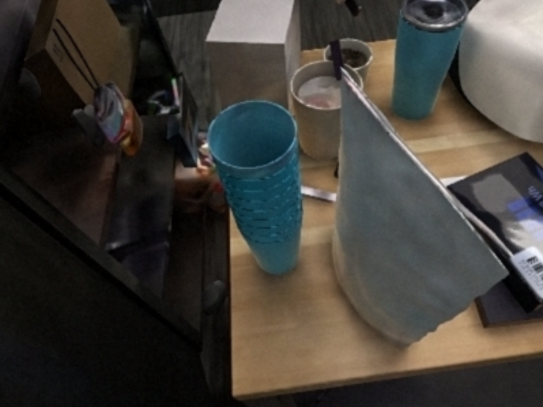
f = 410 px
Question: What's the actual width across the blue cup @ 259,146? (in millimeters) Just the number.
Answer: 80

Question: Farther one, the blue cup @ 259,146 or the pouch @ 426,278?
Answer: blue cup

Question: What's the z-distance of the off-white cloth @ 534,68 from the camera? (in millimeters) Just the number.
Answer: 539

